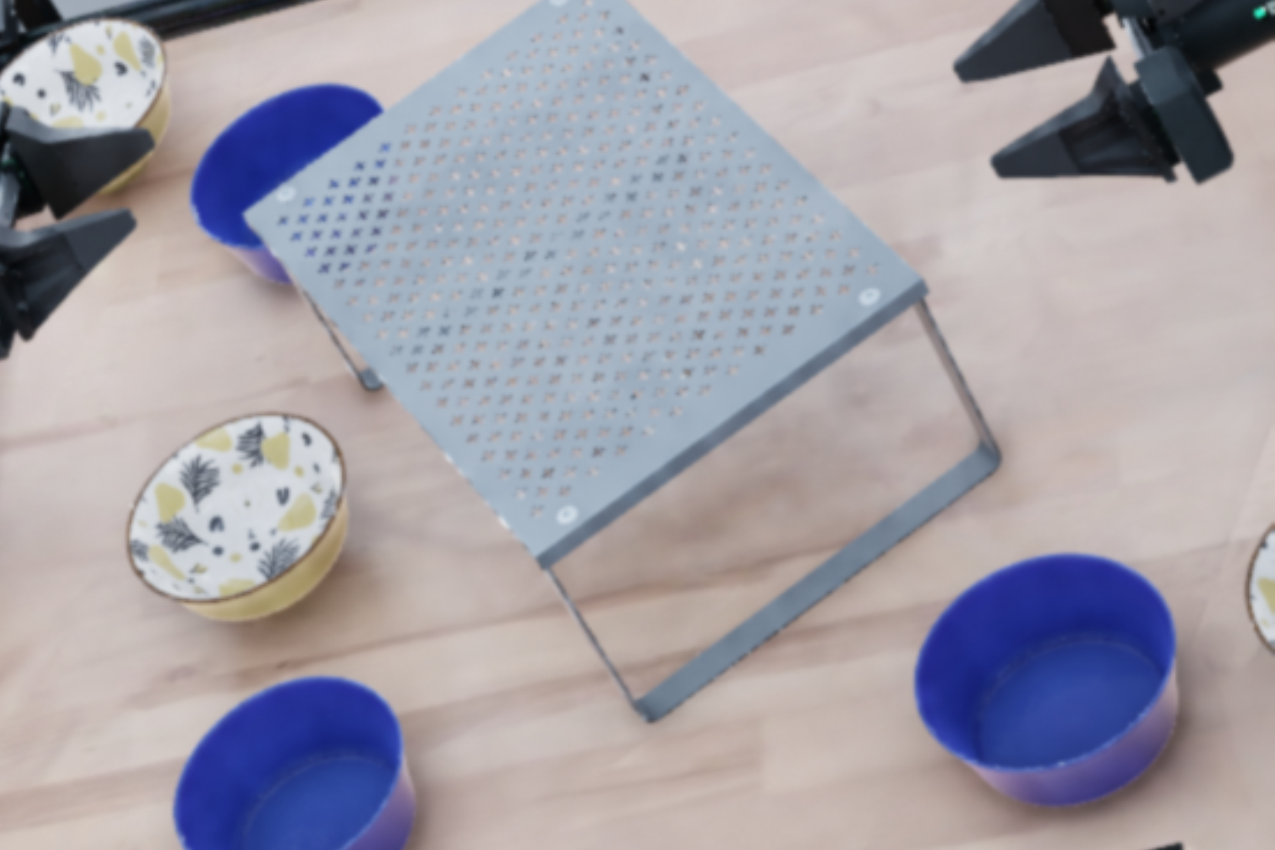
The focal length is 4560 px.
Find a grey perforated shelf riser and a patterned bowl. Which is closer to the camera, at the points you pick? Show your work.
Grey perforated shelf riser: at (800, 352), depth ≈ 207.2 cm
Patterned bowl: at (287, 502), depth ≈ 232.7 cm
Compare the depths: 207.2 < 232.7
Closer: grey perforated shelf riser
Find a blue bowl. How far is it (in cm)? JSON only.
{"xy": [266, 798], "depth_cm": 221.5}
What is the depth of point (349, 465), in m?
2.350
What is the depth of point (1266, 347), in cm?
213.3
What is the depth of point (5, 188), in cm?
230.5
